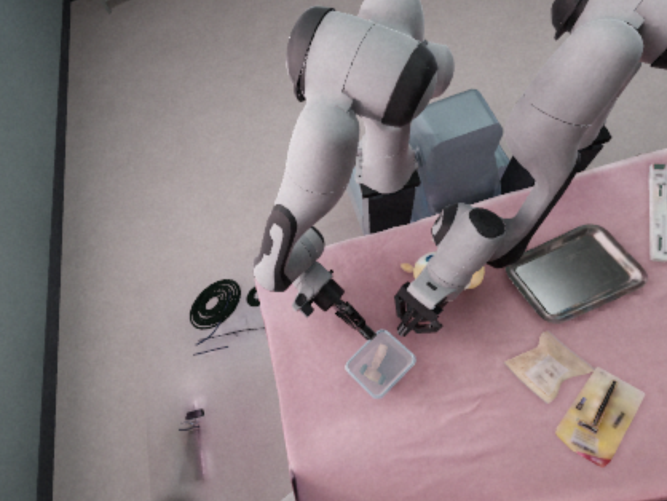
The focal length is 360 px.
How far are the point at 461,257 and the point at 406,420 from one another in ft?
1.361

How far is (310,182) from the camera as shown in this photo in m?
0.564

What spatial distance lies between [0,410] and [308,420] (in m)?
1.562

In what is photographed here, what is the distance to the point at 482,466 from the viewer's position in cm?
77.7

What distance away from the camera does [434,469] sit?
0.779 metres

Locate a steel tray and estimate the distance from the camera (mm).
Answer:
(578, 286), 938 mm

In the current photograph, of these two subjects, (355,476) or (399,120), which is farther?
(355,476)

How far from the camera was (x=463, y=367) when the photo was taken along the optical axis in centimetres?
87.5

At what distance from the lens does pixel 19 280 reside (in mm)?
1704

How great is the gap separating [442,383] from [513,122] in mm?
570

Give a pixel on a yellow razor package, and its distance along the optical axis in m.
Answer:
[610, 410], 0.809 m

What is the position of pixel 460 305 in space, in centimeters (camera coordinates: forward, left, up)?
(94.5, -30.9, -14.9)

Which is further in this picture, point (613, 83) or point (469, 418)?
point (469, 418)

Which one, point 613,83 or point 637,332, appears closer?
point 613,83

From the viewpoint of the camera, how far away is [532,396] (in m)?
0.835

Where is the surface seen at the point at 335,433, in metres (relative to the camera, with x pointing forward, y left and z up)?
(0.828, 0.003, -0.449)

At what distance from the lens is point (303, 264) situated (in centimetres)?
78.0

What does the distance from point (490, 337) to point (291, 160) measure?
65.9 cm

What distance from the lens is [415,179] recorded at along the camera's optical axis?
1113mm

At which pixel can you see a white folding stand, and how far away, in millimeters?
(664, 179), 1032 millimeters
